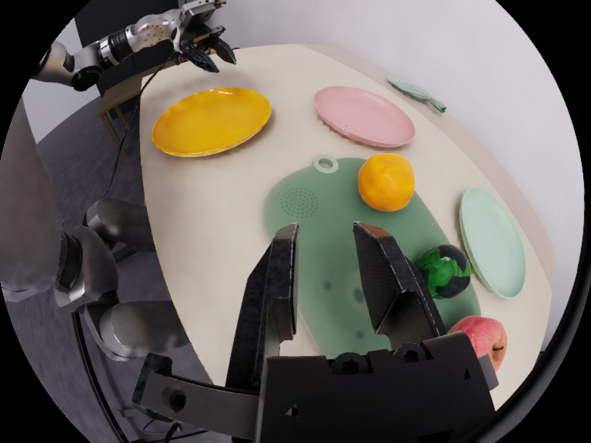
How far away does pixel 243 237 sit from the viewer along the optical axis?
205mm

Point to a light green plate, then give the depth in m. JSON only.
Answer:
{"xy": [491, 220], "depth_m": 0.249}

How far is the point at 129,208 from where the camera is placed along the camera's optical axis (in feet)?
1.13

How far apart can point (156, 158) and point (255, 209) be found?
0.18 m

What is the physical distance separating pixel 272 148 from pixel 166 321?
32.6 centimetres

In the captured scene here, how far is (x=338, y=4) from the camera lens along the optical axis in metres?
0.49

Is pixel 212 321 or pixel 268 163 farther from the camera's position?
pixel 268 163

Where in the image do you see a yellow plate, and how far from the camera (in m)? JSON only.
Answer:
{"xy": [207, 114], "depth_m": 0.298}

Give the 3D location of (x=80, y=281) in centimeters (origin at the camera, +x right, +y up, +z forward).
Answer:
(-31.3, -8.8, 17.6)

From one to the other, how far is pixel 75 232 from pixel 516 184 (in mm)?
1013

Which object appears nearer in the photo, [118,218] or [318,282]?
[318,282]

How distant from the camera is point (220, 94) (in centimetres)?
32.3

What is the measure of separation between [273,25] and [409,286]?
1459 millimetres

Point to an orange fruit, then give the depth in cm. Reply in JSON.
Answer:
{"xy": [387, 177], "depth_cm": 17.7}

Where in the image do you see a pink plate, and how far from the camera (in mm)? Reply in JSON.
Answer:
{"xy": [366, 108], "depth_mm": 350}

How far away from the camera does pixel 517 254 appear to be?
8.31 inches

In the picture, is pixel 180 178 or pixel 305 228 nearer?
pixel 305 228

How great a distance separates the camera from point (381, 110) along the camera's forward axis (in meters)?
0.35

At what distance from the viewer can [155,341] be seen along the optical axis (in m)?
0.24

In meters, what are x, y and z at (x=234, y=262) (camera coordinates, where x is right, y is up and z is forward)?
(-0.059, -0.039, 0.191)

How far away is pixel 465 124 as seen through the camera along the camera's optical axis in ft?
1.40
